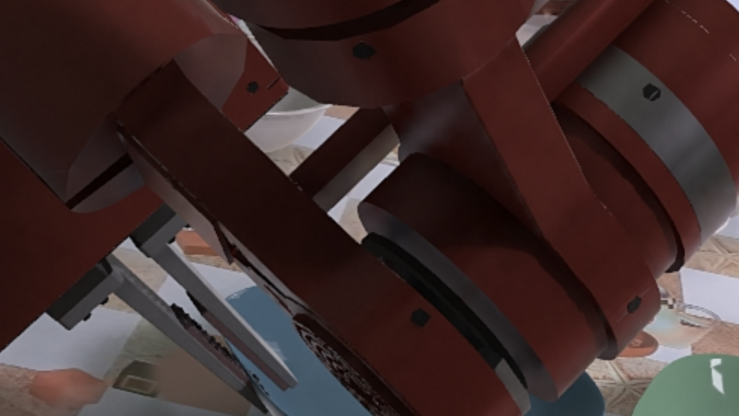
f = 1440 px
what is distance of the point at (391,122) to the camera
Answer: 338mm
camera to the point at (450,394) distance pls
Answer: 312mm
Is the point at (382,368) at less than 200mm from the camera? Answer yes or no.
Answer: No
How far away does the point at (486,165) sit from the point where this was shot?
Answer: 304mm
